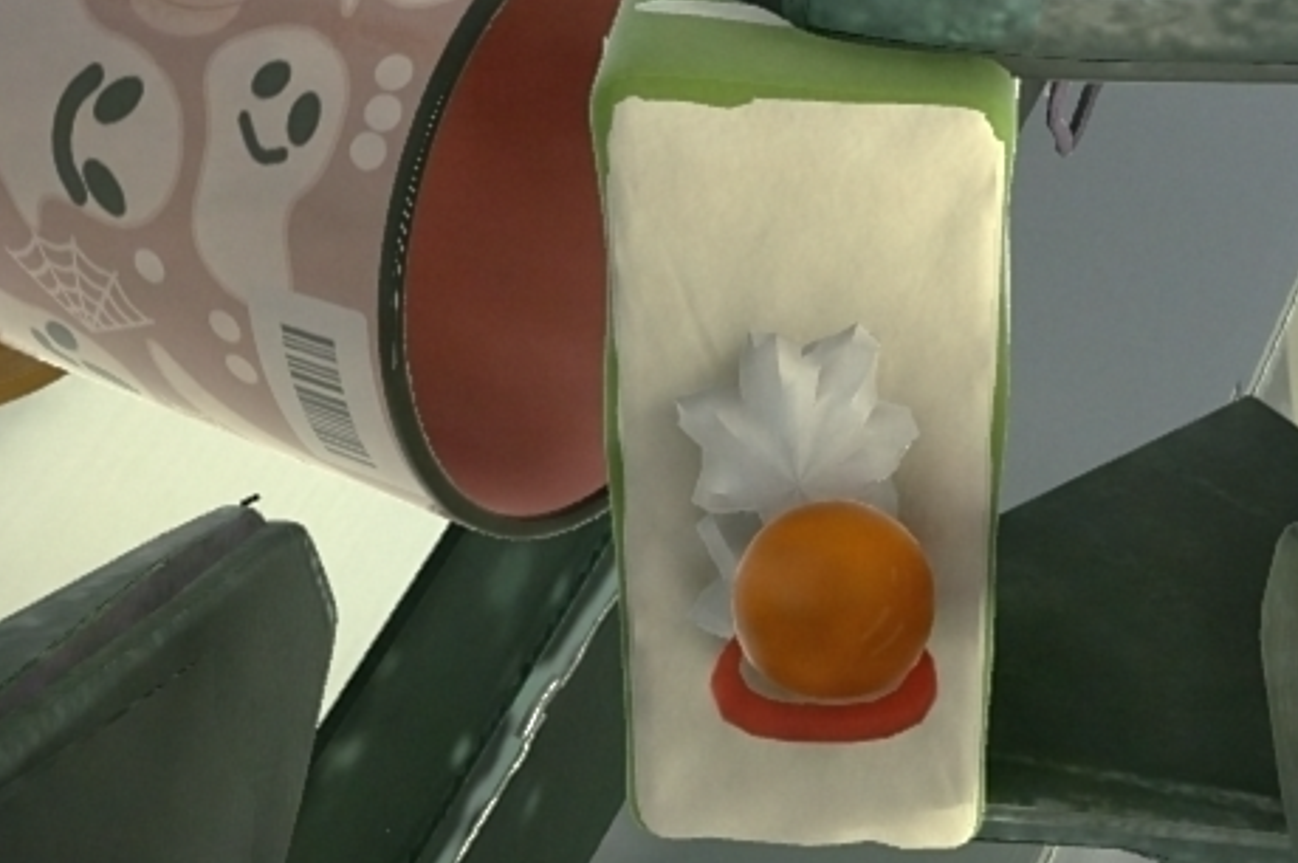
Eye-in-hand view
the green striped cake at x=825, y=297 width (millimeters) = 28
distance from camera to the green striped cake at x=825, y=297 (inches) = 5
